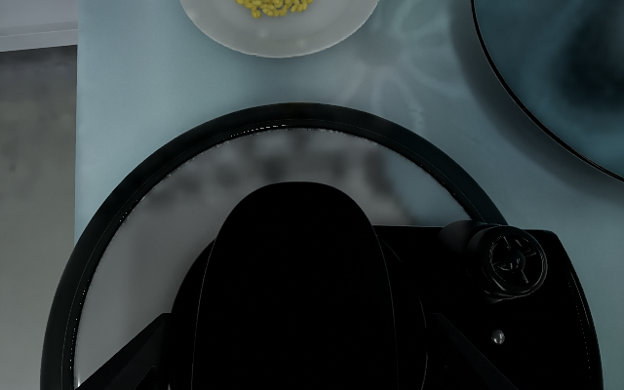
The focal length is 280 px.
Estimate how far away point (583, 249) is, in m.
0.18
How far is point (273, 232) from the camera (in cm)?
8.8
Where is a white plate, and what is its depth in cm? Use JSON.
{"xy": [208, 17], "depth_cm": 20.1}
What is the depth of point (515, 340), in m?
0.12
